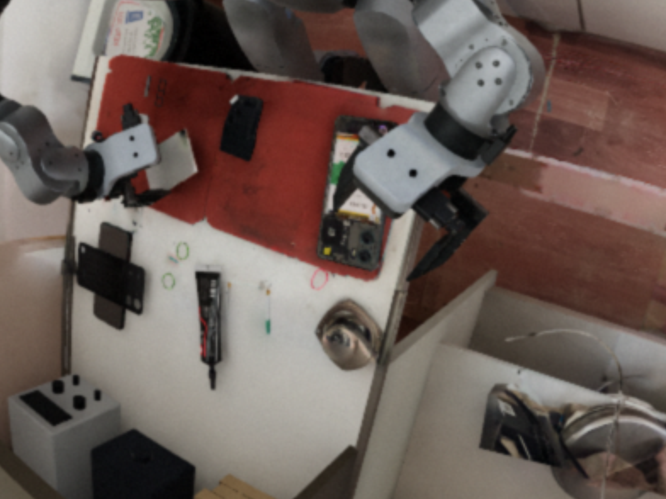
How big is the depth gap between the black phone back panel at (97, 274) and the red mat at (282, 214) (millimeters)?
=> 164 mm
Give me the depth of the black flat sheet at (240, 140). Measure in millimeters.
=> 666 mm
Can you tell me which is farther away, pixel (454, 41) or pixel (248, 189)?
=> Pixel (248, 189)
